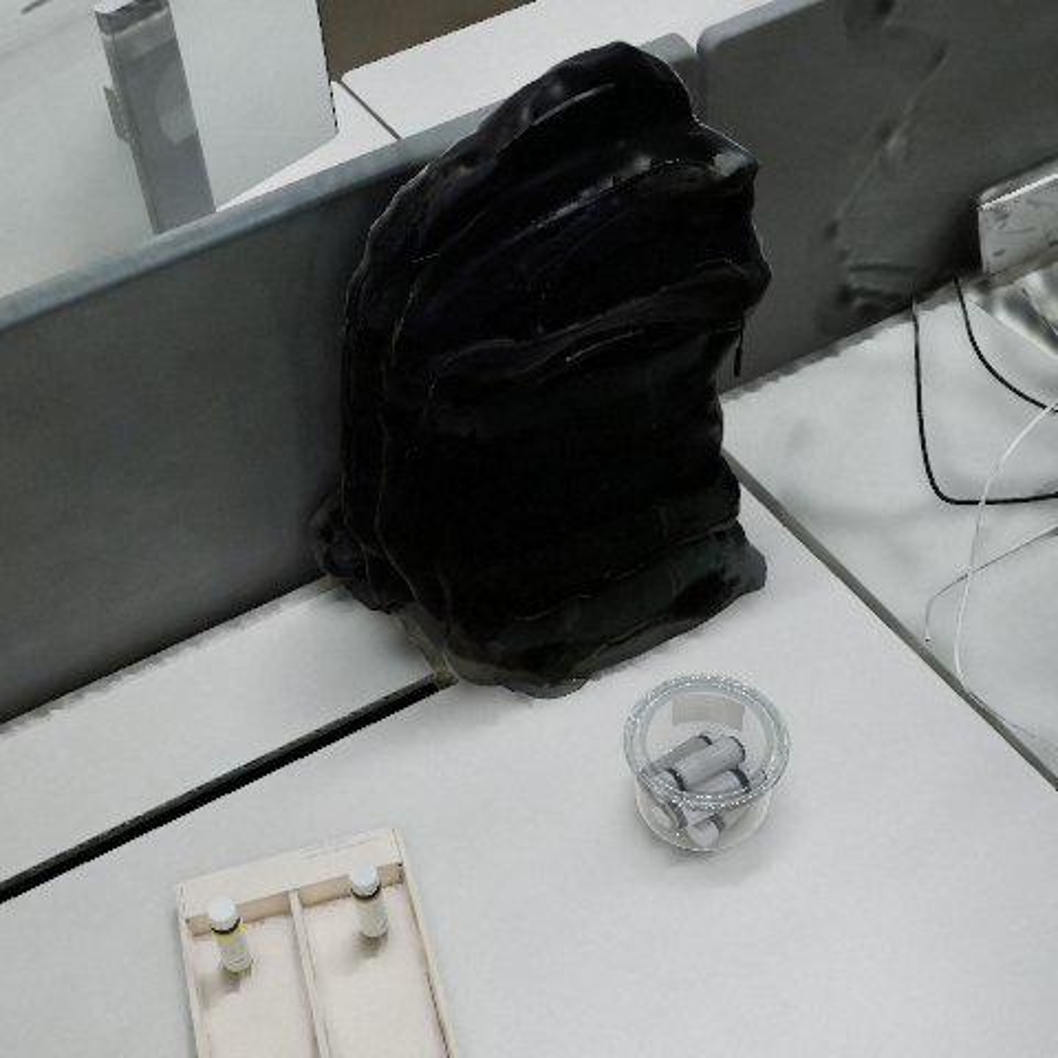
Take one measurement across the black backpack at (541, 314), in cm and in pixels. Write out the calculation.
Physical span ≈ 52.1 cm
Opposite edges: (533, 698), (547, 70)
Span in the image = √((547 - 533)² + (698 - 70)²) = 628 px
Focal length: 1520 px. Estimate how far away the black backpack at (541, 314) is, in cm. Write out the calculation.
Depth = focal length · physical span / span in the image = 1520 · 52.1 / 628 = 126.1 cm
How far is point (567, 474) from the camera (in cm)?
122.7
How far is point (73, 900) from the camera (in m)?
1.228
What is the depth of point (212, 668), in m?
1.374
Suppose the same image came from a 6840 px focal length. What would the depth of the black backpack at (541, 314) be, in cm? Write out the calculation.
Depth = focal length · physical span / span in the image = 6840 · 52.1 / 628 = 567.5 cm
